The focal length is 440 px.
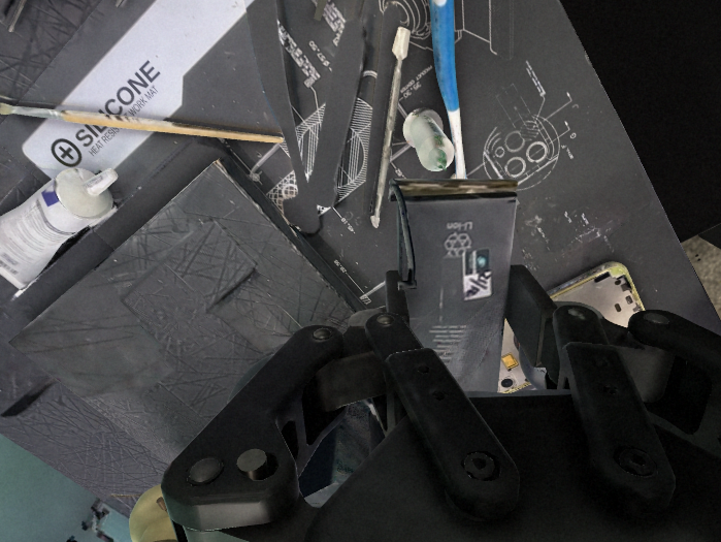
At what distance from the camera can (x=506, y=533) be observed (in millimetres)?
67

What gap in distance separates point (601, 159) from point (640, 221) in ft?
0.19

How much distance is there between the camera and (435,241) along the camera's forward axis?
15.1cm

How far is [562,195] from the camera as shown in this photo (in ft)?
1.03

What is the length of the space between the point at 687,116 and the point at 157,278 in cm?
65.0

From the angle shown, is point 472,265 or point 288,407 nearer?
point 288,407

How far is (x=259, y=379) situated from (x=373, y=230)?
23.8 centimetres

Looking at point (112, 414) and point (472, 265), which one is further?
point (112, 414)

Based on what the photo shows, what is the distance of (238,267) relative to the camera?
0.32 m

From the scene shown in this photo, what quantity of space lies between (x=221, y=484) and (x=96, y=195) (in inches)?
11.15

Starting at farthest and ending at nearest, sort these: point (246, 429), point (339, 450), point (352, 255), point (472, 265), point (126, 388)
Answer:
point (126, 388), point (352, 255), point (339, 450), point (472, 265), point (246, 429)

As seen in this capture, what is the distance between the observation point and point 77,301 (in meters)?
0.34

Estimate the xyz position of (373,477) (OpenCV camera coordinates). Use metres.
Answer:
(0.002, 0.037, 0.078)

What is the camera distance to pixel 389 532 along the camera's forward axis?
2.69 inches

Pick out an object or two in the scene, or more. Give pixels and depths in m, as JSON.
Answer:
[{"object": "white glue tube", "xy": [26, 248], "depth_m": 0.324}, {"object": "thin wooden stick", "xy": [88, 116], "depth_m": 0.295}]

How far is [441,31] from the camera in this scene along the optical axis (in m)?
0.26

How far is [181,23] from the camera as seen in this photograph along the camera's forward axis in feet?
0.91

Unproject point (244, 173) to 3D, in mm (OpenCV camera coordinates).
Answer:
(-82, -69, 315)
